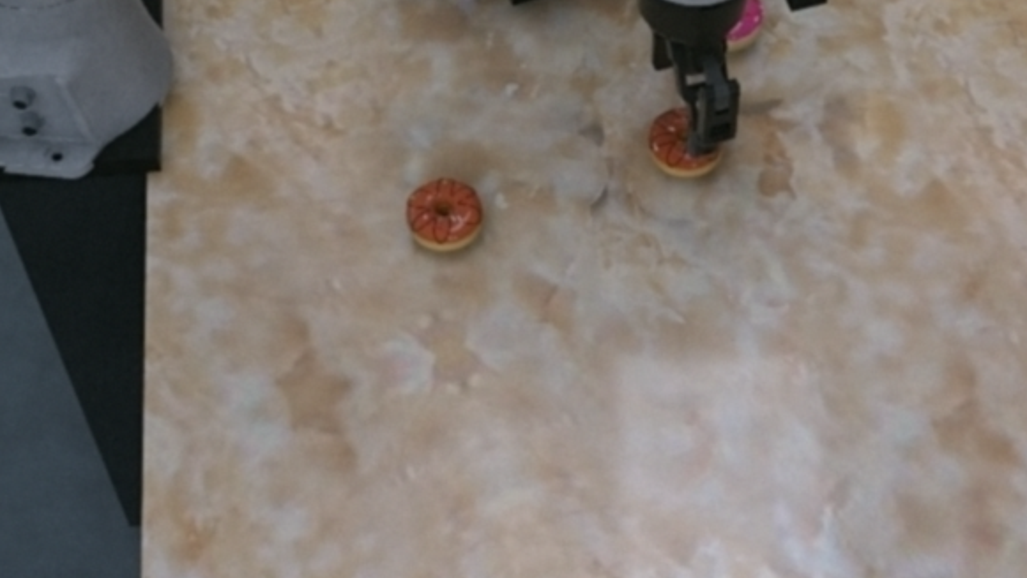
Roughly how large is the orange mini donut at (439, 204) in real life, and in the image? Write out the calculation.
Physical size: about 5.3 cm
Edges: (406, 215), (482, 215)
Apparent size = 482 - 406 = 76 px
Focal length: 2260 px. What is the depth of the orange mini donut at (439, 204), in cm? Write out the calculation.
Depth = focal length * physical size / apparent size = 2260 * 5.3 / 76 = 157.6 cm
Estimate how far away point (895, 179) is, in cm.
165.1
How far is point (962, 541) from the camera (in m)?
1.518
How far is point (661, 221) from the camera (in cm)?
163.2
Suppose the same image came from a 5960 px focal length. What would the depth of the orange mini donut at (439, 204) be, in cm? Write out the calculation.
Depth = focal length * physical size / apparent size = 5960 * 5.3 / 76 = 415.6 cm
